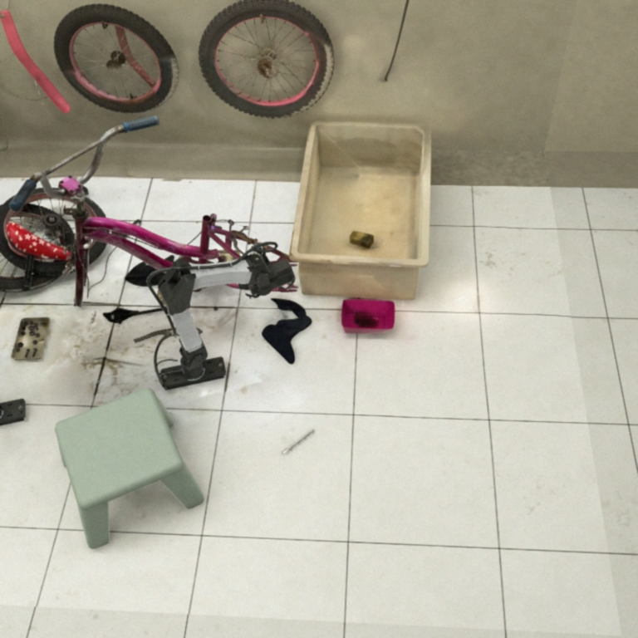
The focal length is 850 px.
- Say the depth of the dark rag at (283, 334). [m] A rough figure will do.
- 2.7m.
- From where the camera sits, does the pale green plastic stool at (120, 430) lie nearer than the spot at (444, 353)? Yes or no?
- Yes.
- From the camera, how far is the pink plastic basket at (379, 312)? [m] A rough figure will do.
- 2.8m.
